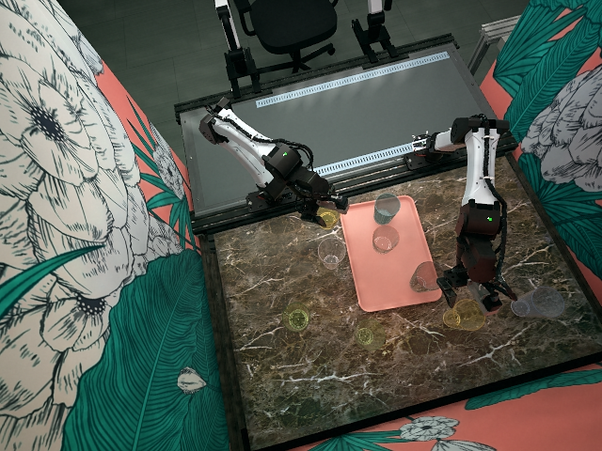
**Question:** From where this photo was taken, how far away is the tall pale blue glass seen at (547, 300)?
**Answer:** 943 millimeters

**Question:** How far is the short glass seen at (384, 233) located from the tall yellow glass seen at (468, 309)?
**Answer:** 337 millimeters

**Question:** Estimate depth: the short glass seen at (384, 233).
**Answer:** 1107 millimeters

**Question:** Where along the depth axis is the clear glass seen at (333, 247), counting from the camera?
**Answer:** 1069 millimeters

**Question:** Compare the depth of the teal glass seen at (385, 209) and the tall yellow glass seen at (468, 309). Which is farther?
**Answer:** the teal glass

